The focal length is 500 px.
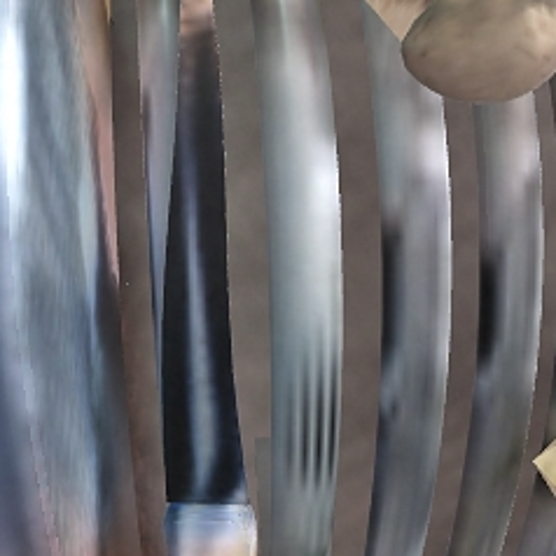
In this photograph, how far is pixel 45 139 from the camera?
84 mm

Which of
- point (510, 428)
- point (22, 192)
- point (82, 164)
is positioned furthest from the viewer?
point (510, 428)

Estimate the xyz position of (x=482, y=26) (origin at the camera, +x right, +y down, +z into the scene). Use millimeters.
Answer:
(44, -51, 89)

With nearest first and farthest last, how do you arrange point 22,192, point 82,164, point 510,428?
1. point 22,192
2. point 82,164
3. point 510,428

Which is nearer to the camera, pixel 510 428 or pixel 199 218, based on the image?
pixel 199 218

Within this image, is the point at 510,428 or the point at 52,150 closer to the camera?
the point at 52,150

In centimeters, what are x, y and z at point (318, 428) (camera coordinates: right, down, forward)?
(1.2, 4.0, 13.0)

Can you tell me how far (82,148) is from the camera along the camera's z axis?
0.359 feet

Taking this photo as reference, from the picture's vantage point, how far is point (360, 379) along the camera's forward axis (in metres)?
1.04

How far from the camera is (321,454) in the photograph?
13.1 centimetres

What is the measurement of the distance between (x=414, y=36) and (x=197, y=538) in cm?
12.9

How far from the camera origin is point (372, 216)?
3.300 ft

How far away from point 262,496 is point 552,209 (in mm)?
880

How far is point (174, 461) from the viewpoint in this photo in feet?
0.39

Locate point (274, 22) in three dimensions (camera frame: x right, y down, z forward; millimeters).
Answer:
(1, -67, 119)

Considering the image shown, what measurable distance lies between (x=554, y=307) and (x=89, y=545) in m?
1.19

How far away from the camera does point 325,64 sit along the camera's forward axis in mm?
125

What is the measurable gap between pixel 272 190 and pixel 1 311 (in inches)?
3.00

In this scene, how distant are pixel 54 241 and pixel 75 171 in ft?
0.07

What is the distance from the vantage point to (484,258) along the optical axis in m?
0.14

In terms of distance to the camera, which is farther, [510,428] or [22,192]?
[510,428]

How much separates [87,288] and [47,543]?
0.06m

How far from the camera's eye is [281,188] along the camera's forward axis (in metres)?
0.12
